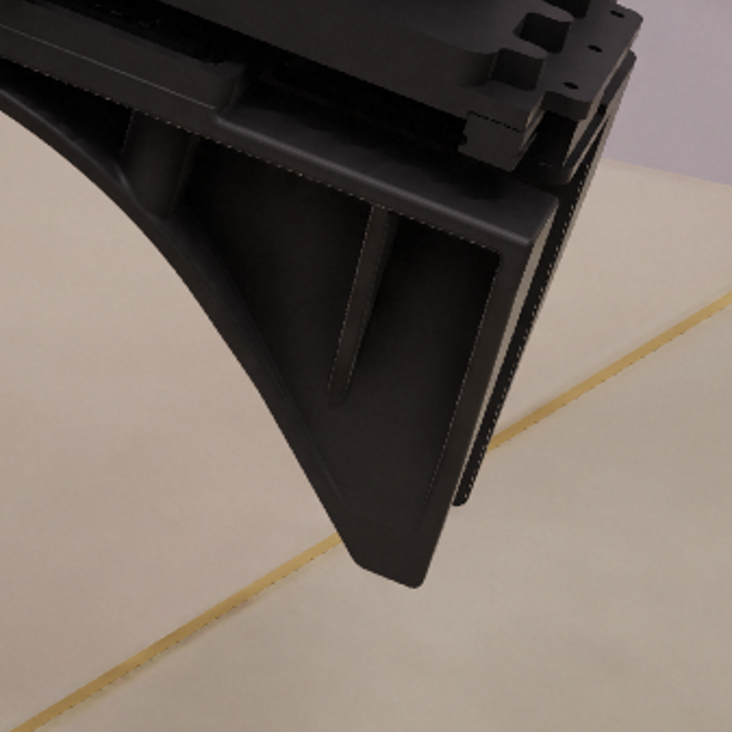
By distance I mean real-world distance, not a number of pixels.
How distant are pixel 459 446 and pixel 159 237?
0.059 meters

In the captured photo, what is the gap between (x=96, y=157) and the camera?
1.412 ft

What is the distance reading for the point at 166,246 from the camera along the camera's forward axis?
436mm

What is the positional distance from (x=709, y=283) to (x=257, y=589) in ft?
0.780

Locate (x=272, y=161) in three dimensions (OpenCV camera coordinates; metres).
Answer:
(-0.014, -0.031, 0.417)

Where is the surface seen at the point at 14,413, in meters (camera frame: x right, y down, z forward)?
(-0.101, 0.014, 0.789)

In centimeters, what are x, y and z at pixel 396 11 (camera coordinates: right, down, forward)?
(0.5, -5.3, 41.1)

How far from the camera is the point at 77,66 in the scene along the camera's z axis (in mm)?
419

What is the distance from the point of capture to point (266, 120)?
42.1 cm

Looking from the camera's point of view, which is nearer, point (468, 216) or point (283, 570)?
point (468, 216)

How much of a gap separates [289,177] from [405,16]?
0.128 feet

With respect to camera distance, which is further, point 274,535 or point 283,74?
point 274,535

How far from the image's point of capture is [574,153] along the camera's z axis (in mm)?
434

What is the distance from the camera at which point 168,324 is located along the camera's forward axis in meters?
0.847

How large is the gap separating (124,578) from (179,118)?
291 millimetres

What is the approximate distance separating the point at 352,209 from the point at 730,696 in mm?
234

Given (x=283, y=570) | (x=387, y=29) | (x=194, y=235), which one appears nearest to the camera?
(x=387, y=29)

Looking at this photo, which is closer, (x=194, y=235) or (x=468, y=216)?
(x=468, y=216)

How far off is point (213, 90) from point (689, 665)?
272 mm

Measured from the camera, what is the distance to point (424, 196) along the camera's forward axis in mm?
414

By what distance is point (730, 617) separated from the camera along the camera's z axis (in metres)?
0.663

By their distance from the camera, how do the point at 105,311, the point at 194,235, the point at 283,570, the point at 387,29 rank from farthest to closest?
the point at 105,311, the point at 283,570, the point at 194,235, the point at 387,29

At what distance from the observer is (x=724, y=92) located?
169.0 cm
